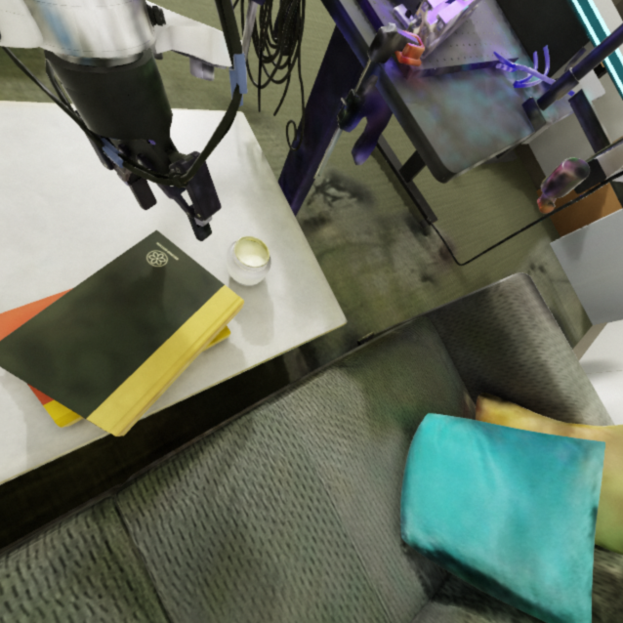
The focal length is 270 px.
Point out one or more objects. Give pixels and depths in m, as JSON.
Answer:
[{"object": "round container", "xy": [257, 257], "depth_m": 0.502}, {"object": "teal pillow", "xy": [518, 552], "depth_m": 0.378}]

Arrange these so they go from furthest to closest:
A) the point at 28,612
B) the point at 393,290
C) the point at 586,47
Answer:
the point at 393,290 → the point at 586,47 → the point at 28,612

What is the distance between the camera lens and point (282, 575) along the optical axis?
42.3 cm

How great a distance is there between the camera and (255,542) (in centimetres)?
43.0

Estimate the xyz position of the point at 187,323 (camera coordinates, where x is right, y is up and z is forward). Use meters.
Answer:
(-0.173, -0.023, 0.391)

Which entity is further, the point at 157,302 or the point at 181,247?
the point at 181,247

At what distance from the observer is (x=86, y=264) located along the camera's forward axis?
0.451m

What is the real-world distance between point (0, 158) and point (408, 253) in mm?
1404

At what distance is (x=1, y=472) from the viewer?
33.2 centimetres

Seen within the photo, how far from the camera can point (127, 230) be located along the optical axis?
49.2 cm

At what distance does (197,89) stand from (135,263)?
3.985ft

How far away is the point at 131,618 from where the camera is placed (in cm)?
36.8

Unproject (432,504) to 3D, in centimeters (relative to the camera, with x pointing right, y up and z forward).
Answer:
(23.0, -36.6, 44.9)

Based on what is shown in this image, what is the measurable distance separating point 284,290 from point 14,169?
0.449 meters

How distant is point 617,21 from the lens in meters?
0.697

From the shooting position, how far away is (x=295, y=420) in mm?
513

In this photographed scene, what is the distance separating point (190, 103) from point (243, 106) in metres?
0.228

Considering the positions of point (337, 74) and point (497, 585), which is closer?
point (497, 585)
